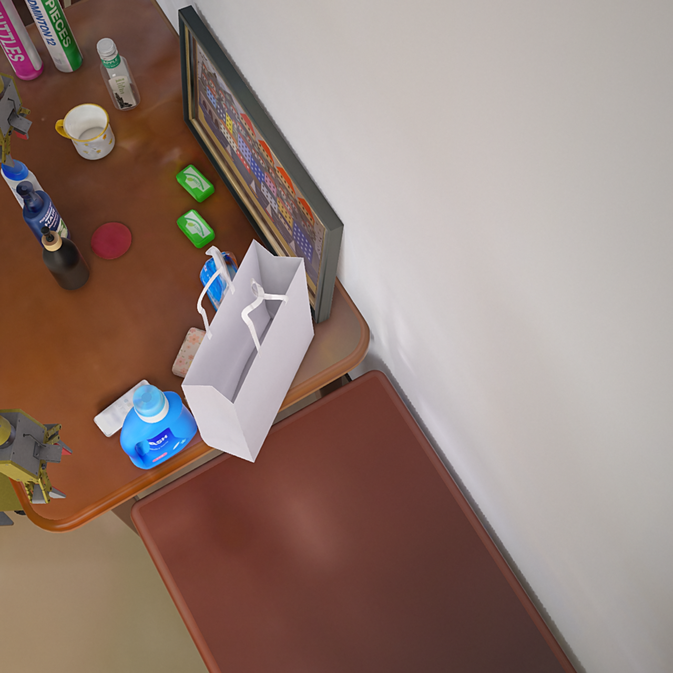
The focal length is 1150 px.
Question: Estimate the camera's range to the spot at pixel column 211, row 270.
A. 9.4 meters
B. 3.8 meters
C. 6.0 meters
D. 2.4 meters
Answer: D

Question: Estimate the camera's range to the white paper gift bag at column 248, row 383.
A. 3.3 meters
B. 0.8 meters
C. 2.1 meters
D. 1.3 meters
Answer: C

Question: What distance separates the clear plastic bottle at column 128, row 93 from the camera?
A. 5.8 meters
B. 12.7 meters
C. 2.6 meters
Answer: C

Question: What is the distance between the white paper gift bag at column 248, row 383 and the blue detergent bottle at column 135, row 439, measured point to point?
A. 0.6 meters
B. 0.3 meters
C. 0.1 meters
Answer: B

